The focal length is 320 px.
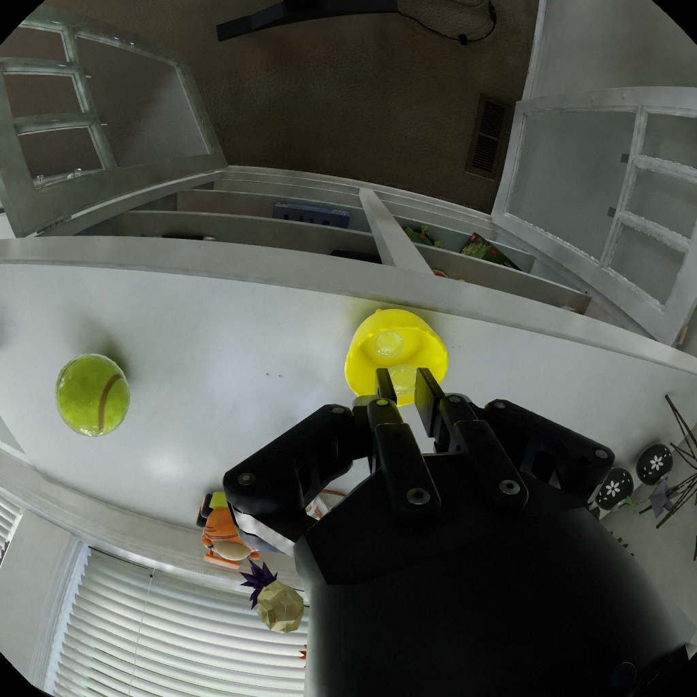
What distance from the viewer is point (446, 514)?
7.1 centimetres

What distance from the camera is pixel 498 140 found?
96.2 cm

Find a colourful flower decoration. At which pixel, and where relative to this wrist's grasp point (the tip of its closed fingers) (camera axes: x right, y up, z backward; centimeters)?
(271,609), offset (-8.0, -15.6, 1.1)

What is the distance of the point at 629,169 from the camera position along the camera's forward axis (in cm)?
40.1

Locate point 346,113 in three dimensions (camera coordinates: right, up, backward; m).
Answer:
(-0.006, 0.849, -0.933)

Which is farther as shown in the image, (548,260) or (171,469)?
(548,260)

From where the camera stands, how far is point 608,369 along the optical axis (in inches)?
8.85

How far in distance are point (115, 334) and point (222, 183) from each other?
3.249 ft

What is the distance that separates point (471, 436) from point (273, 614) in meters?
0.189

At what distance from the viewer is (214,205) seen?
0.753m

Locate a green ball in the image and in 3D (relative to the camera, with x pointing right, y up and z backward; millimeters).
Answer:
(104, 401), at (-172, -37, -177)

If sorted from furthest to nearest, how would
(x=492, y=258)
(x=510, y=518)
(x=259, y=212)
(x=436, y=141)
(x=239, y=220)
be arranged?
(x=436, y=141), (x=259, y=212), (x=492, y=258), (x=239, y=220), (x=510, y=518)

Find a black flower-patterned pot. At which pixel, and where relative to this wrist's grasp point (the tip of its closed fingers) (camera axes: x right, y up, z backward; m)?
(614, 497), offset (0.345, -0.188, -0.129)

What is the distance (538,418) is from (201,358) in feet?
0.685

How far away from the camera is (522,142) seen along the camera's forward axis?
821 millimetres

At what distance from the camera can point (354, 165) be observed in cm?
104.9

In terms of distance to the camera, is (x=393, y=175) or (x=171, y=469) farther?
(x=393, y=175)

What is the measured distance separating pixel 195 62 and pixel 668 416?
164.4 cm

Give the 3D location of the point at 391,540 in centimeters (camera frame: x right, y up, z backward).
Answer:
(1.0, -4.5, -6.4)

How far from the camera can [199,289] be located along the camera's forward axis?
7.15 inches
